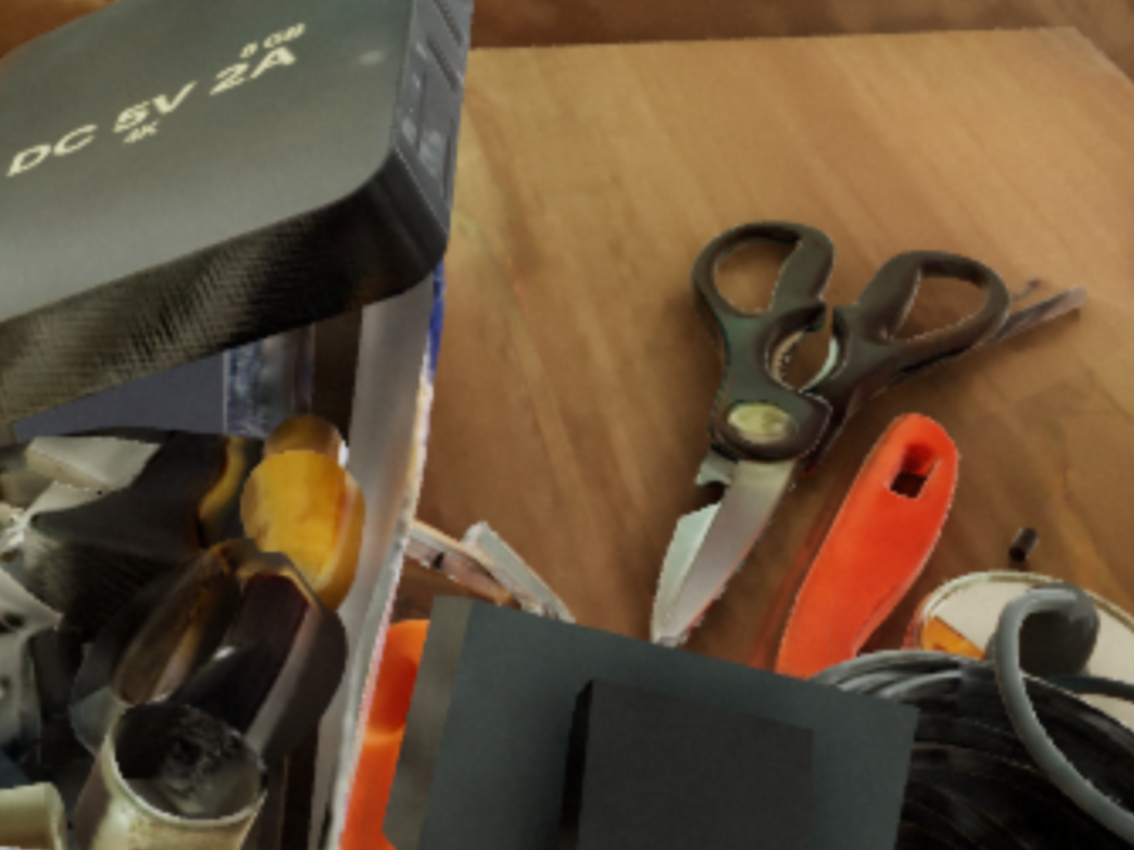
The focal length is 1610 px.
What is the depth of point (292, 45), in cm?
31.3
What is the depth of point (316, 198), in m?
0.266
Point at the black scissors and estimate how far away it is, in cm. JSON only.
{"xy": [770, 458], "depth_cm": 38.5}
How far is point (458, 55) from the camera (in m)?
0.318
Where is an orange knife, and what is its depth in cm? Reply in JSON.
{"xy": [837, 604], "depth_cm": 35.3}
